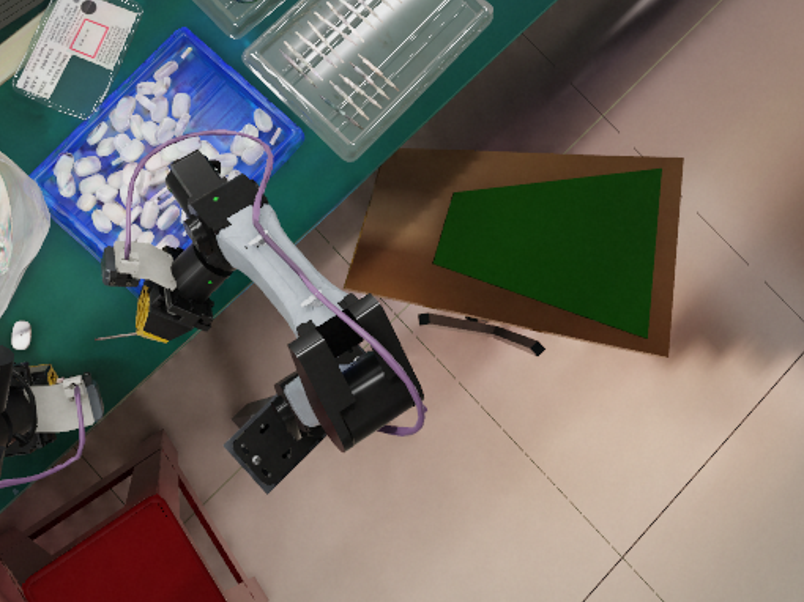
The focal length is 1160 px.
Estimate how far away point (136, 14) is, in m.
1.550
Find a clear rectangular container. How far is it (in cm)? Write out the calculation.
Location: (70, 79)
Opposite edges: (36, 28), (119, 67)
Size in pixels = sqrt((119 - 36)^2 + (67 - 28)^2) = 92 px
Real size ≈ 12.1 cm
Depth = focal length * real size / size in pixels = 1160 * 12.1 / 92 = 152.6 cm
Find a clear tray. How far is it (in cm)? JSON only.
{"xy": [446, 13], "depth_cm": 160.8}
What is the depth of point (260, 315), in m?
2.227
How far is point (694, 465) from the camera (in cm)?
225.9
